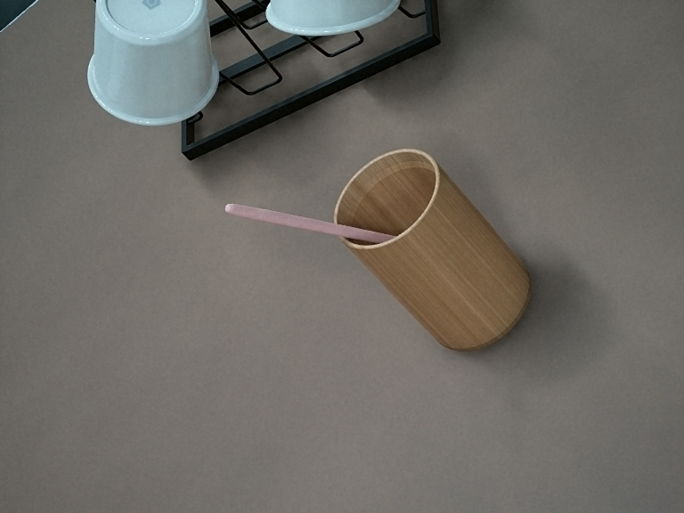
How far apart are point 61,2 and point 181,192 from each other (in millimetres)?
318

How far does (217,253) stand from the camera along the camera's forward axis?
78.88 inches

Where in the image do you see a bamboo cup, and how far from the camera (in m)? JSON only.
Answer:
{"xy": [489, 298], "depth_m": 1.767}

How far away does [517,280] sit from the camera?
178.6 centimetres

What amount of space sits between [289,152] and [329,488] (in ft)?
1.076

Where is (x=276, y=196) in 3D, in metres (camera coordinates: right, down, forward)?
(-0.049, -0.045, 2.005)

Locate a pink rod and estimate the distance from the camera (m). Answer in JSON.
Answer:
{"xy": [370, 235], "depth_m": 1.742}

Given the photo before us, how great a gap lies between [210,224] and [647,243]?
1.300 ft

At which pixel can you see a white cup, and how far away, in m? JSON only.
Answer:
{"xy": [135, 61], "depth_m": 1.959}

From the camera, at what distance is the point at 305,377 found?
1.875 m

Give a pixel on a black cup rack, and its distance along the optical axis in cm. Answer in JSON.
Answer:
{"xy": [375, 65], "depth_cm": 201.4}

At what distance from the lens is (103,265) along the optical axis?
2.069m

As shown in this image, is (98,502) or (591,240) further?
(98,502)

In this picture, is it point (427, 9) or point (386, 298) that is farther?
point (427, 9)

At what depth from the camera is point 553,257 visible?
1.810 meters

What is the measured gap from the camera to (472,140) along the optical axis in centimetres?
192.2

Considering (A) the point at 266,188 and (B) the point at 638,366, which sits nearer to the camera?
(B) the point at 638,366

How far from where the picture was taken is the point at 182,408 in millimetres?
1926

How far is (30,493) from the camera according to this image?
6.437 feet

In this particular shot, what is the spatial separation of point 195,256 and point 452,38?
253 millimetres

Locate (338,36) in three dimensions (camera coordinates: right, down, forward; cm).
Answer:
(-0.2, -17.0, 207.4)
